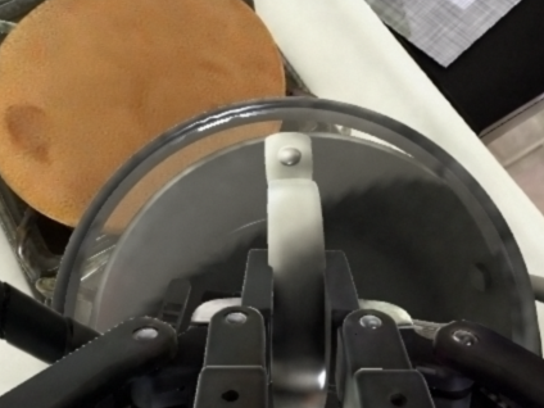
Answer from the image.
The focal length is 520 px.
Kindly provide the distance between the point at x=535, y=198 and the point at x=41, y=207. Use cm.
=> 130.9cm.
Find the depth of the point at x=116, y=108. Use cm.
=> 30.8cm.
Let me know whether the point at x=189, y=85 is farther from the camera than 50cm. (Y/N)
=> N.
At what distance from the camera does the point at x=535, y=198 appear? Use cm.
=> 132.2cm.
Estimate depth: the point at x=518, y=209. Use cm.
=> 31.7cm.
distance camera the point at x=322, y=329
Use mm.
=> 135mm.
